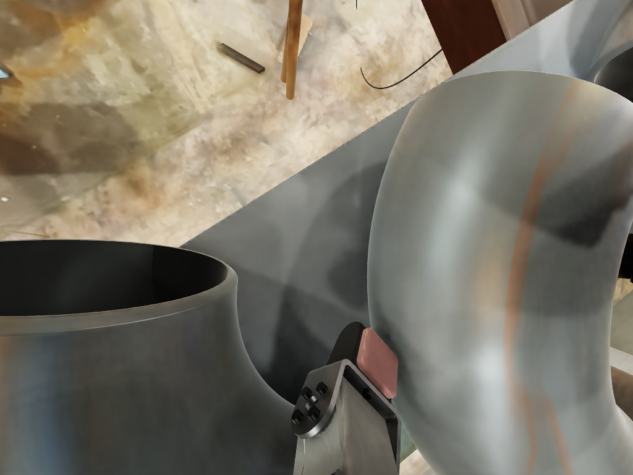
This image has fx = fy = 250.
- viewer distance to the dark rectangular bar located at (239, 57) (m): 1.213
- depth to the spot at (57, 107) (m): 1.107
- greater camera distance (the spot at (84, 136), the spot at (186, 334)): spot at (84, 136)
- the spot at (428, 133) depth (from camera) (m): 0.111
- distance from the dark rectangular bar located at (239, 57) to the spot at (428, 133) (m): 1.450
- Euclidean distance the spot at (41, 32) to the spot at (92, 39) (m): 0.188
- distance between the spot at (186, 334) and the spot at (57, 107) (m): 1.640
